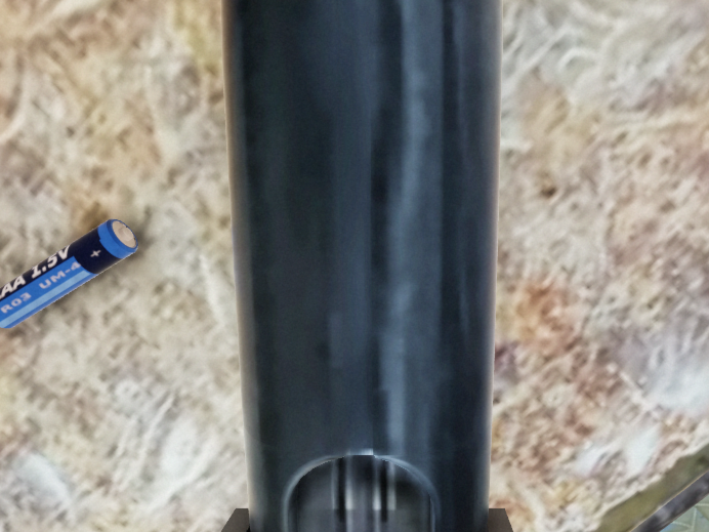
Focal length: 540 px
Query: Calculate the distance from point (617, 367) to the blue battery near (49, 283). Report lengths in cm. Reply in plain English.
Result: Looks like 15 cm.
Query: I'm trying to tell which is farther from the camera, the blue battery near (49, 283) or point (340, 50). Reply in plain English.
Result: The blue battery near (49, 283), it's more distant.
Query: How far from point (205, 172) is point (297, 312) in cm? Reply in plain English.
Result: Looks like 8 cm.
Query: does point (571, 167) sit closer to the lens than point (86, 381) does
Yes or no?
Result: Yes
